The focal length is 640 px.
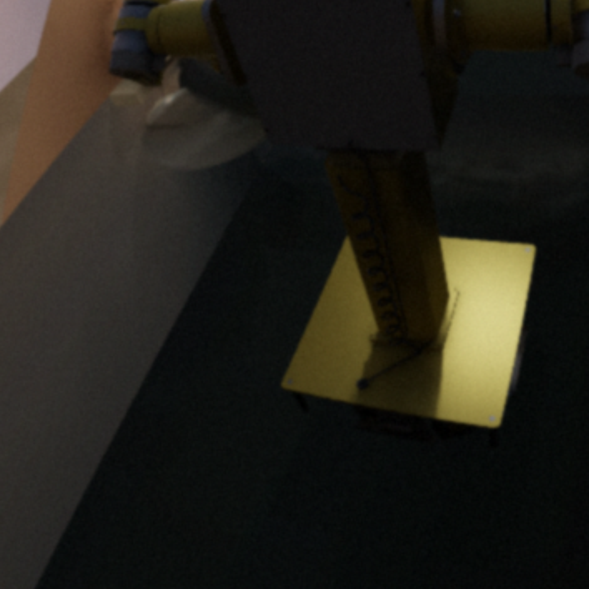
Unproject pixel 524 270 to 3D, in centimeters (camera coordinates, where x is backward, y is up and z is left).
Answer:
(-146.1, 4.5, -54.9)

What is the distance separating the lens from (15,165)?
138.8cm

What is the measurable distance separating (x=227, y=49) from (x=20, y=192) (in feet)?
2.423

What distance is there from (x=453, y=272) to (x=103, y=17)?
1.140 m

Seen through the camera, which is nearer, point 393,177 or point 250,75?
point 250,75

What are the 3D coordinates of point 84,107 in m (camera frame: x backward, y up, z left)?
(-1.559, 0.474, 0.558)

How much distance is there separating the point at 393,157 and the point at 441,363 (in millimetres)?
547

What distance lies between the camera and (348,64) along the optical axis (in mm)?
867

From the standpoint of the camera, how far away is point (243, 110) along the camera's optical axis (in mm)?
1741

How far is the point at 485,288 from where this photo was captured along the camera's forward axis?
1.466 metres

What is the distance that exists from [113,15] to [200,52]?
0.768 metres

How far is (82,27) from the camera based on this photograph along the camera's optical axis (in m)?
1.493

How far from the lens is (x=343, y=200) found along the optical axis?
1.133 meters

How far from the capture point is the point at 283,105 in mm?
982

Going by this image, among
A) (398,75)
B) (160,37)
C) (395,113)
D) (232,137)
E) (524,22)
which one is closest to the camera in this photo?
(524,22)

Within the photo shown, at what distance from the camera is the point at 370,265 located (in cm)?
126.1

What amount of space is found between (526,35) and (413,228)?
0.451m

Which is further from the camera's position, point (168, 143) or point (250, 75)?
point (168, 143)

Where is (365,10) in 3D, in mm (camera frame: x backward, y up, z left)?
(-782, 374, -94)

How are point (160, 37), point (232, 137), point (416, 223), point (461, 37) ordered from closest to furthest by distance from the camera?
point (461, 37)
point (160, 37)
point (416, 223)
point (232, 137)

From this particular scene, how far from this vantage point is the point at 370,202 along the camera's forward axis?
3.640ft

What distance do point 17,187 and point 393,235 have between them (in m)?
0.885

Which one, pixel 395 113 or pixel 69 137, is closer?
pixel 395 113
